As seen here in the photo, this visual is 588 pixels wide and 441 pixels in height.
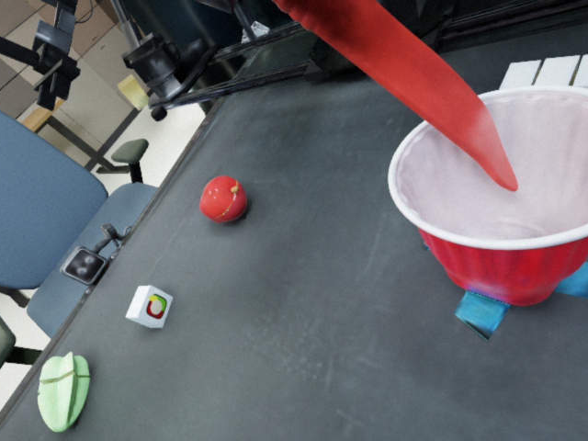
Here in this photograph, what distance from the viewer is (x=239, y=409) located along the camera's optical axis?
9.76 inches

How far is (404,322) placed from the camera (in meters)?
0.233

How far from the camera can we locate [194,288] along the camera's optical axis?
13.79 inches

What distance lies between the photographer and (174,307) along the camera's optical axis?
0.348m

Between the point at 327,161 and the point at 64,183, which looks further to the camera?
the point at 64,183

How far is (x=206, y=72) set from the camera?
92.1 cm

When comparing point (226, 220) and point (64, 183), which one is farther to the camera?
point (64, 183)

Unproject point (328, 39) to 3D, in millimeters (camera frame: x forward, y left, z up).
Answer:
(114, -13, 67)

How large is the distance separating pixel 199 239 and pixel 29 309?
2.743ft

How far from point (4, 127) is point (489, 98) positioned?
1.183m

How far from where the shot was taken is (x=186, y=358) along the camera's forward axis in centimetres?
29.9

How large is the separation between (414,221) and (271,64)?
578mm

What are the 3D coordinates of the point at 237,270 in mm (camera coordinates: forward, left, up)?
(337, 64, -56)

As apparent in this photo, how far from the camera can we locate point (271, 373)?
0.254 meters

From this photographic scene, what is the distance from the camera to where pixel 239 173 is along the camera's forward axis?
1.463 feet

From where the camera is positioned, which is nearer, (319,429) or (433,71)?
(433,71)

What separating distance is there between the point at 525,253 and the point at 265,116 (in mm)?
439

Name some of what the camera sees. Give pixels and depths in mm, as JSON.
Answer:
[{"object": "red toy apple", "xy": [219, 205], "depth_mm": 347}, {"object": "green star fruit", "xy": [61, 406], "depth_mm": 302}]
